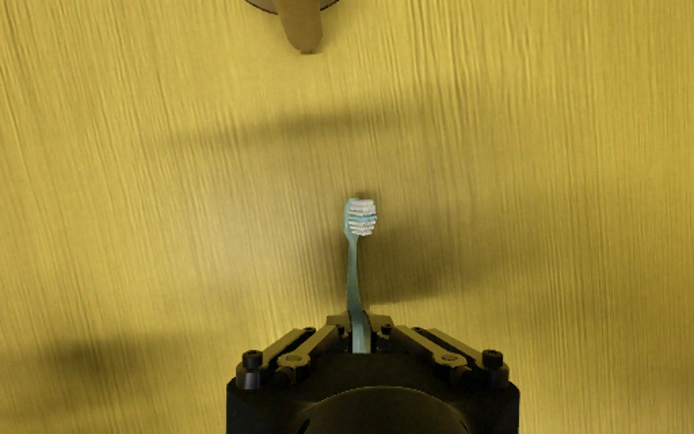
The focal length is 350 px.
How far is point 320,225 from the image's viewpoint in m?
0.238

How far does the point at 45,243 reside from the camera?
0.236 metres

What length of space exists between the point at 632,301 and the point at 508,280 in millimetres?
91

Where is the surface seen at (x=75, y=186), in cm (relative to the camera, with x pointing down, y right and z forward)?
(-2.0, -18.0, 23.2)

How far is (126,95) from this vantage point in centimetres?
22.6

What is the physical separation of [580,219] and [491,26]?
142 millimetres

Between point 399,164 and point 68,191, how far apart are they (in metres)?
0.221

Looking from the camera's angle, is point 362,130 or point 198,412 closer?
point 362,130

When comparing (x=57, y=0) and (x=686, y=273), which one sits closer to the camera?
(x=57, y=0)

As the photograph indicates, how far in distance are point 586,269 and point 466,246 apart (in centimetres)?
8.7

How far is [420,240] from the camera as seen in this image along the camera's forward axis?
241 mm

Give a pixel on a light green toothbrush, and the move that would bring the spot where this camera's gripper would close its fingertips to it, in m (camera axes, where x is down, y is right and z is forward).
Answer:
[357,213], offset (-0.065, 0.001, -0.025)

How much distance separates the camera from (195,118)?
22.8cm

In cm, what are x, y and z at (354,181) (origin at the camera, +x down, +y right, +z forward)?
(-2.4, 0.5, 23.5)

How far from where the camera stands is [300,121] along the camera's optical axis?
0.754 feet

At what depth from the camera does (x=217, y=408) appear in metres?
0.252

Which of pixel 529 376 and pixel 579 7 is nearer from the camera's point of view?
pixel 579 7

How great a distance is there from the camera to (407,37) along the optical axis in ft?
0.739
